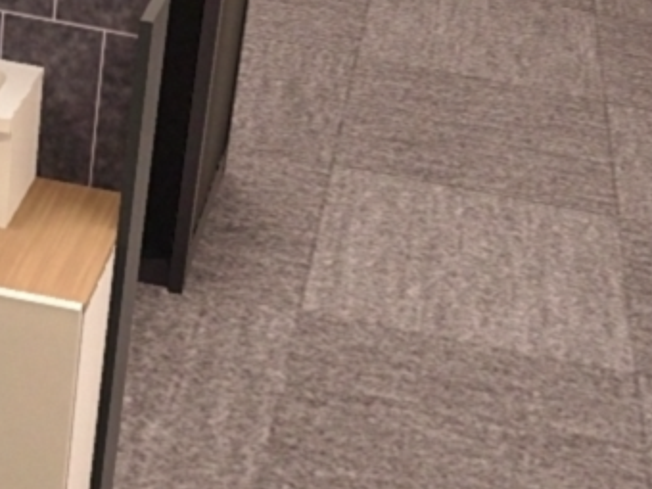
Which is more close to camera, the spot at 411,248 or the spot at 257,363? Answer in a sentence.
The spot at 257,363 is nearer the lens.
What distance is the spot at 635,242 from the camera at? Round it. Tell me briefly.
Around 9 ft.
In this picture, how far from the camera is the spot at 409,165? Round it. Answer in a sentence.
It's about 9 ft away.
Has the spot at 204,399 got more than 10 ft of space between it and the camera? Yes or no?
no
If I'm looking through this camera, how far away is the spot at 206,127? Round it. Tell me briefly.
8 ft, roughly.
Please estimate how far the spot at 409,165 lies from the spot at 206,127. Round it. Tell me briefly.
Best guess: 2 ft.
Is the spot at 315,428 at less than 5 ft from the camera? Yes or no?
no
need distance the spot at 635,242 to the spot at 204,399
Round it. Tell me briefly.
Around 3 ft.
